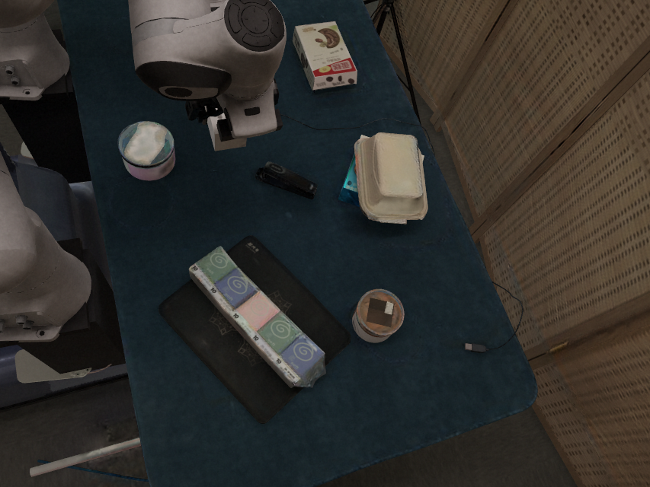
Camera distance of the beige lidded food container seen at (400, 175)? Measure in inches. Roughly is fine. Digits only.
40
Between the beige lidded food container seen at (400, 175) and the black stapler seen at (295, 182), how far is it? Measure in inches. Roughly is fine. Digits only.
8
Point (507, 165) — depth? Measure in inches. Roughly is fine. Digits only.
69
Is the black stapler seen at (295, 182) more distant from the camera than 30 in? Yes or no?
Yes
